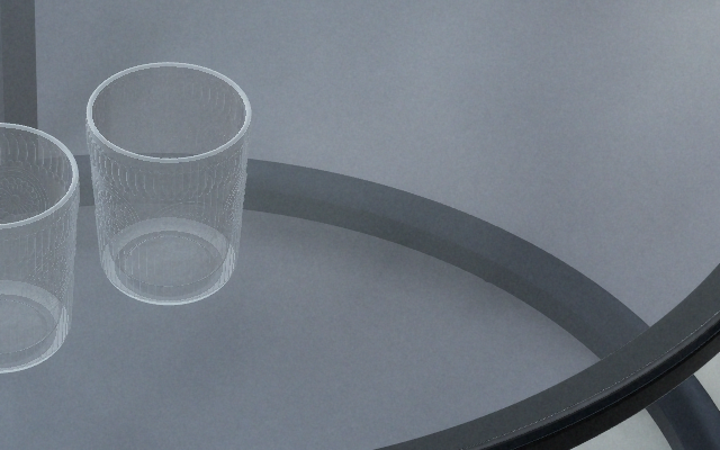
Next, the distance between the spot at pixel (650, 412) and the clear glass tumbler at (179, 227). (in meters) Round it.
0.7 m
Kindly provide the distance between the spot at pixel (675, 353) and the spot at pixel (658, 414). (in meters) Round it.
0.6 m
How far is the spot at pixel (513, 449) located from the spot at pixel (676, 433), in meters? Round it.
0.6 m
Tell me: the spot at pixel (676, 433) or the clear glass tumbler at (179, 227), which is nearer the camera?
the clear glass tumbler at (179, 227)
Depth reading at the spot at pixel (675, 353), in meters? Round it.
1.4 m
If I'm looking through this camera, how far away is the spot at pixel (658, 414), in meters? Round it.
2.0 m
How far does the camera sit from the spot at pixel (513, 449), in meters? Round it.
1.3 m
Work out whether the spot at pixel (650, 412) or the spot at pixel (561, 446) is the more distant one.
the spot at pixel (650, 412)
